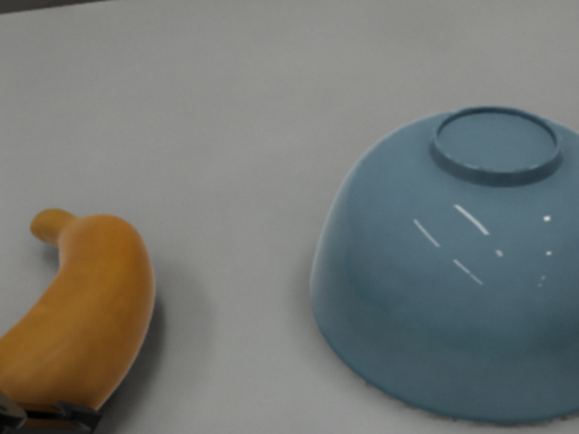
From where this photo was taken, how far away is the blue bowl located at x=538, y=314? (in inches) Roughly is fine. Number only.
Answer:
10
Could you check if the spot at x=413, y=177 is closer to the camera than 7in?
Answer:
no
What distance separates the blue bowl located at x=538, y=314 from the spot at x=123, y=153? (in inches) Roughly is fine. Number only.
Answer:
10
